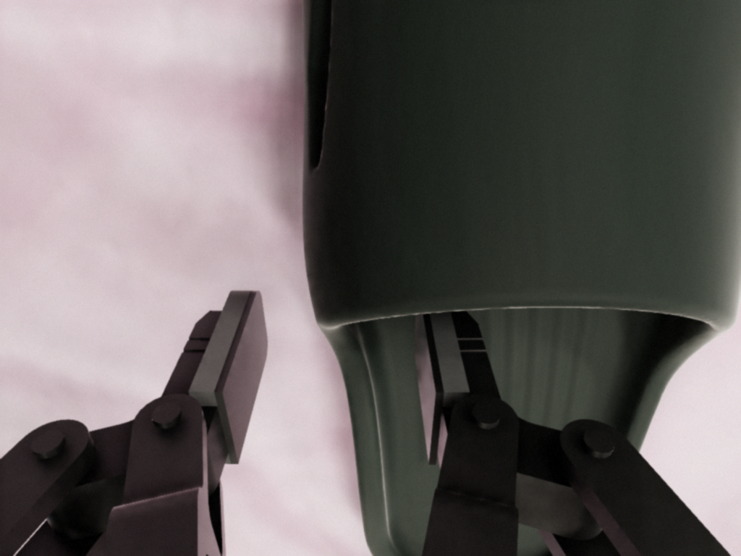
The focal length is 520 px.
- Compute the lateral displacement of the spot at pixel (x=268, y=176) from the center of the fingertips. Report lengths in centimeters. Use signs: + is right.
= -2.2
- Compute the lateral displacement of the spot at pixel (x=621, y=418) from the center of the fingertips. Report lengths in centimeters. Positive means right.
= +8.8
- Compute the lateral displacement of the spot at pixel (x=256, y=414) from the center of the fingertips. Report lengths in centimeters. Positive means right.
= -3.2
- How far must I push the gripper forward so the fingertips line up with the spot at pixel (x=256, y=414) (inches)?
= 0.9
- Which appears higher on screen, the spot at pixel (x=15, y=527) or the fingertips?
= the fingertips
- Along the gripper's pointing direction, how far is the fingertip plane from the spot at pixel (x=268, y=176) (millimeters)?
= 40
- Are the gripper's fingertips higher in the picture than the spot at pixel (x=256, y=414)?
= yes
